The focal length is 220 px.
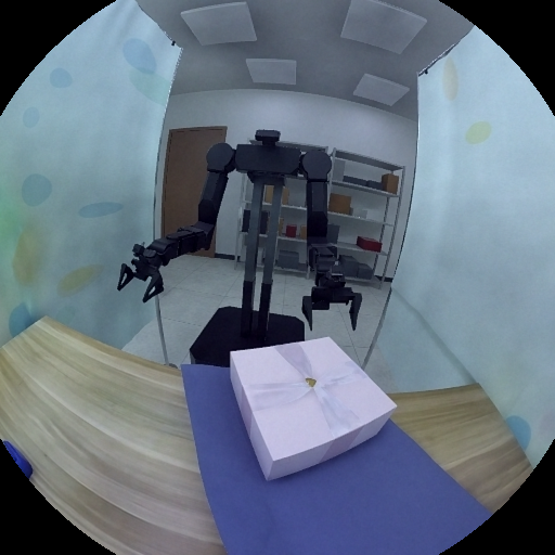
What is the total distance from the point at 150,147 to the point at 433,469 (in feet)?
3.66

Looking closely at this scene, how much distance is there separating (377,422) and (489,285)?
0.41 meters

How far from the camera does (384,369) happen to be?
138.9cm

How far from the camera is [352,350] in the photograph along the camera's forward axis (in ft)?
5.22

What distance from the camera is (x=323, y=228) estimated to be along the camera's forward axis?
87.9 cm

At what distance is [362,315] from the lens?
2.16 metres

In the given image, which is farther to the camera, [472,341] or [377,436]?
[472,341]

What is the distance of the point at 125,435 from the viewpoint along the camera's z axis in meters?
0.17

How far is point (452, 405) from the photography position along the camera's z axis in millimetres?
257

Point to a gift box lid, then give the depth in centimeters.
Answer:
(281, 414), 18.8 centimeters

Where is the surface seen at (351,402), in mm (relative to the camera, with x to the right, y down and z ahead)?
(82, 138, 207)

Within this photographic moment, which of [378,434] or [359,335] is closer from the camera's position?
[378,434]

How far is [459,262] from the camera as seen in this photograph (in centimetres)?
44.4

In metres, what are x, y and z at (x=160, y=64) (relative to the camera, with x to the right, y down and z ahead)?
(-0.447, -0.816, 0.475)

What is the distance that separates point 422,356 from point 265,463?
630 mm

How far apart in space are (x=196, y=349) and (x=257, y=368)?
0.94m

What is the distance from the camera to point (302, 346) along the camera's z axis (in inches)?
11.90
